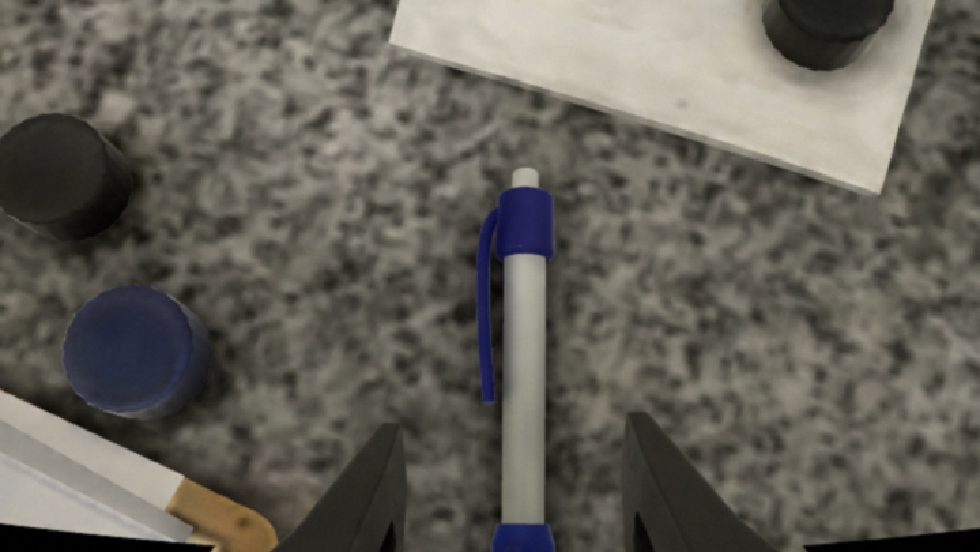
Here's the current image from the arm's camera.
(1) Along the gripper's forward direction, how far do the fingertips have left to the black vial cap near column 835, row 4? Tell me briefly.
Solution: Close to 3.6 inches.
(2) Is the blue cap near column 138, row 375 left or right of the gripper, and by how much? Tell me briefly.
Solution: Approximately 2.9 inches to the left.
(3) How far left or right of the fingertips is the black vial cap near column 835, row 4? Tell me briefly.
Solution: Approximately 2.7 inches to the right.
(4) With respect to the gripper, is point column 758, row 68 located on the left or on the right? Answer in a sentence.
Solution: For point column 758, row 68, it's right.
